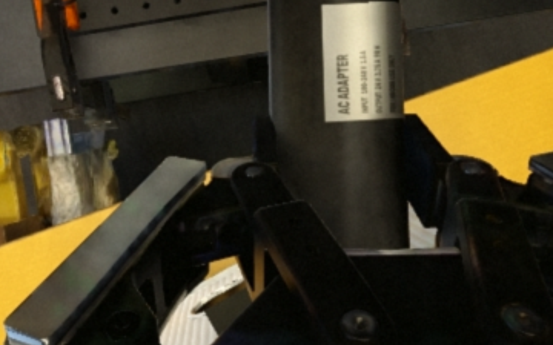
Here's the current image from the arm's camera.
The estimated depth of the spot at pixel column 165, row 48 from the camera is 39.9 cm.
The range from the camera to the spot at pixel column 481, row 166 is 13.0 cm.
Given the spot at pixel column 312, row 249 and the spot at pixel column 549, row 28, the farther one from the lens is the spot at pixel column 549, row 28.
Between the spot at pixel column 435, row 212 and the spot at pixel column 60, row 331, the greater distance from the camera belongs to the spot at pixel column 435, row 212.
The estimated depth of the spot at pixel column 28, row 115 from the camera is 109.8 cm.
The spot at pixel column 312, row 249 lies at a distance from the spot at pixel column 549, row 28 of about 133.2 cm.
